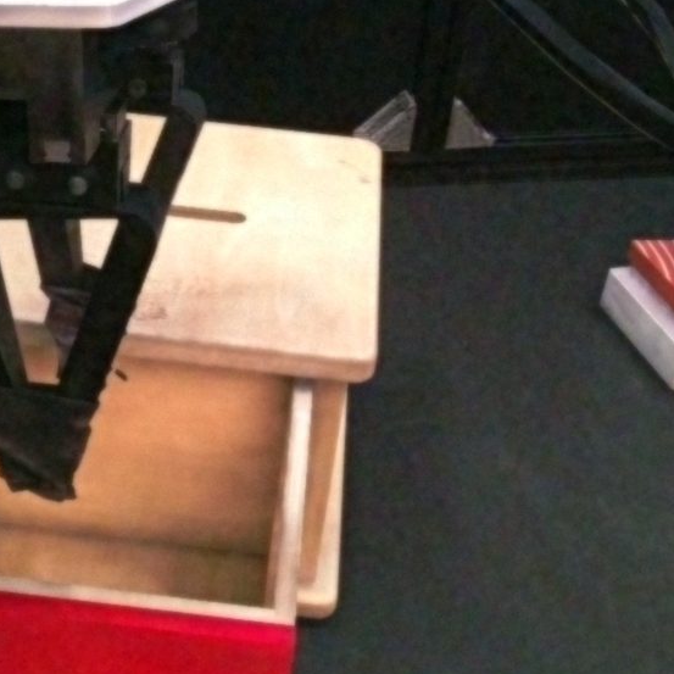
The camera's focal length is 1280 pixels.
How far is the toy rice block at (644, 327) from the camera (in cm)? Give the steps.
Actual span ≈ 2.4 cm
Opposite edges: (630, 340), (670, 306)
Span in the image = √((670 - 630)² + (340 - 306)²) = 52 px
Distance = focal length · actual span / span in the image = 1280 · 2.4 / 52 = 59.1 cm
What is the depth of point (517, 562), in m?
0.46
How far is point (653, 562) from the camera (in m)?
0.47
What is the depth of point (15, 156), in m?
0.24
